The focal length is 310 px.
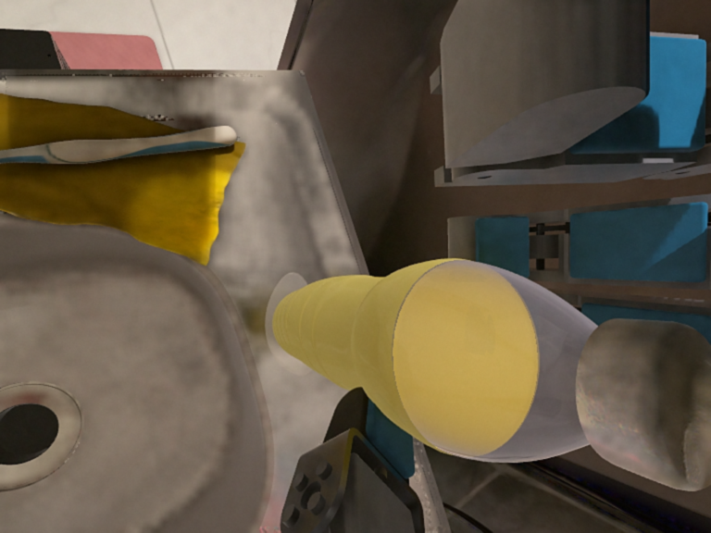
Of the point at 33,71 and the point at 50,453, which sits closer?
the point at 33,71

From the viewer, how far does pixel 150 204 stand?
0.811 ft

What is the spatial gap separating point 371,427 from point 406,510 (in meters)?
0.02

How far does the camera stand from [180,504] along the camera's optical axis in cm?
33.5

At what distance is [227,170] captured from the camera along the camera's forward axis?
276 millimetres

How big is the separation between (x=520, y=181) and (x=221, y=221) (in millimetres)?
250

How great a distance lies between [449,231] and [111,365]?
0.39m

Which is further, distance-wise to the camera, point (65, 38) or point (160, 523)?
point (65, 38)

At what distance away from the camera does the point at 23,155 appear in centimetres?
20.4

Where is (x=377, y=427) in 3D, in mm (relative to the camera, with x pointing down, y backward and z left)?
(48, -93, -6)

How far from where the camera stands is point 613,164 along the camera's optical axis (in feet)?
0.21

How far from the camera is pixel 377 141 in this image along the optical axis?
1.270 feet

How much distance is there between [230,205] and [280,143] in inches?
3.19

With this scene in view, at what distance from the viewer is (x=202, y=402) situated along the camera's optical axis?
0.36 m

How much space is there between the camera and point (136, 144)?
23.6 cm

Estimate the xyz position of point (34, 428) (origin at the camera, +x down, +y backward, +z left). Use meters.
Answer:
(0.169, -0.324, 0.334)

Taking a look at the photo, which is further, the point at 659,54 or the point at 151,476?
the point at 151,476
